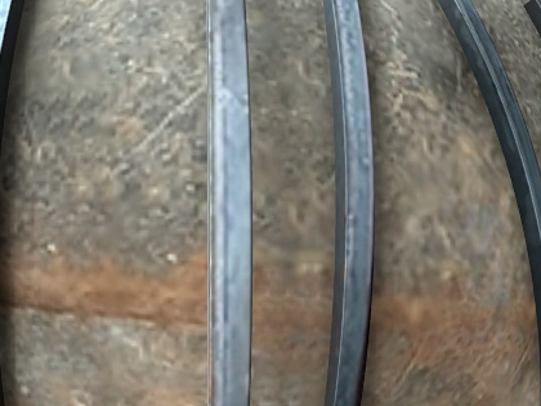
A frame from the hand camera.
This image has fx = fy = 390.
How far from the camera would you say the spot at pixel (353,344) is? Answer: 126 mm.
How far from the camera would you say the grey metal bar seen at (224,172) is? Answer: 98 mm.
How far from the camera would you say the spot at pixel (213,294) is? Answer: 94 mm.
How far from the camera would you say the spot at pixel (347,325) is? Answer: 126 mm.
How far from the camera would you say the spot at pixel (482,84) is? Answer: 153 mm.
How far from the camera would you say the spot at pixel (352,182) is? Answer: 130 mm.
